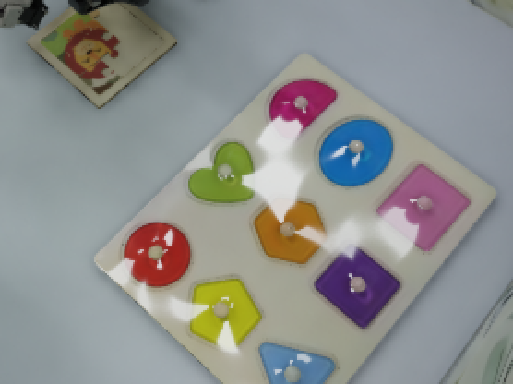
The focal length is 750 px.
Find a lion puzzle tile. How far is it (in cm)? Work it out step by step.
Pixel: (83, 21)
Opposite edges: (62, 27), (99, 24)
Size in the image = sqrt((99 - 62)^2 + (27 - 24)^2) = 37 px
True size: about 3.7 cm
Distance from the camera = focal length * true size / size in the image = 750 * 3.7 / 37 = 75.0 cm
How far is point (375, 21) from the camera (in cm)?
77.7
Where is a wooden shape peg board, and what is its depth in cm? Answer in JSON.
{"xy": [301, 296], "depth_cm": 63.4}
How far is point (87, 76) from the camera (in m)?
0.744
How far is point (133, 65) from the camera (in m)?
0.752
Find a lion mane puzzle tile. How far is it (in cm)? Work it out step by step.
Pixel: (91, 78)
Opposite edges: (82, 62), (110, 86)
Size in the image = sqrt((110 - 82)^2 + (86 - 62)^2) = 37 px
True size: about 3.9 cm
Distance from the camera = focal length * true size / size in the image = 750 * 3.9 / 37 = 79.1 cm
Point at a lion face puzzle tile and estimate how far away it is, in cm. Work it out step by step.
Pixel: (78, 67)
Opposite edges: (68, 68), (97, 45)
Size in the image = sqrt((97 - 68)^2 + (68 - 45)^2) = 37 px
True size: about 3.8 cm
Distance from the camera = focal length * true size / size in the image = 750 * 3.8 / 37 = 77.0 cm
